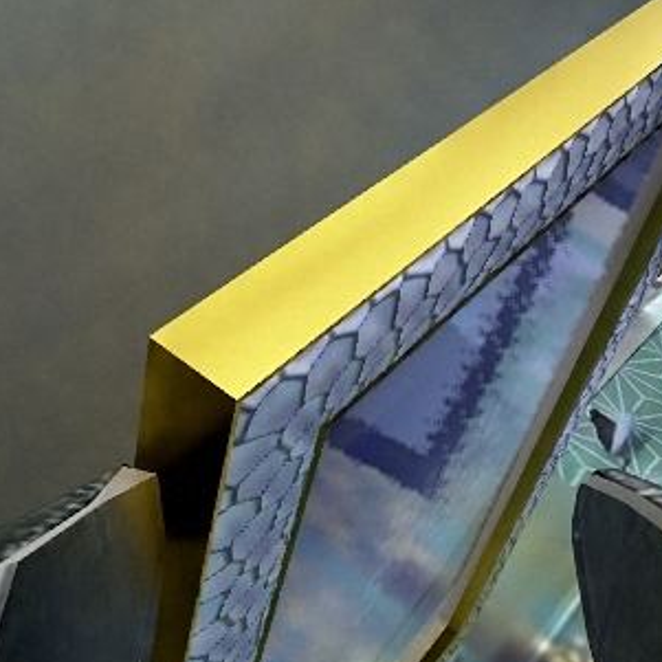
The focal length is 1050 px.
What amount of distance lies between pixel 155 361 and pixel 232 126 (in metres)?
0.15

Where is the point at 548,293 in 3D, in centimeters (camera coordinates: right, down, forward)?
(5.3, -0.9, 25.4)

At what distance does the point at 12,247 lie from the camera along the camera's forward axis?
217 mm

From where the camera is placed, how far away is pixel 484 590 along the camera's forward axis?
1.504 feet

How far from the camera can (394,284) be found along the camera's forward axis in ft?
0.44

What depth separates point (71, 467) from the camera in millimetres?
283

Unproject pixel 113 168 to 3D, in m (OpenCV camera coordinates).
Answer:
(-0.048, -0.036, 0.229)

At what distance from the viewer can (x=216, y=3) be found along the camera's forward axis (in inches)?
8.93

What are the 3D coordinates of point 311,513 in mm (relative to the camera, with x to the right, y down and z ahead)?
(-3, 31, 185)

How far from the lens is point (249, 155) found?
0.27 m

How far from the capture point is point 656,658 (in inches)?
3.89

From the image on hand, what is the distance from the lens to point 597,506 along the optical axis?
0.390 ft

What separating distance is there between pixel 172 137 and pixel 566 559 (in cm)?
42.4

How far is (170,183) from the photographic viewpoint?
249 mm
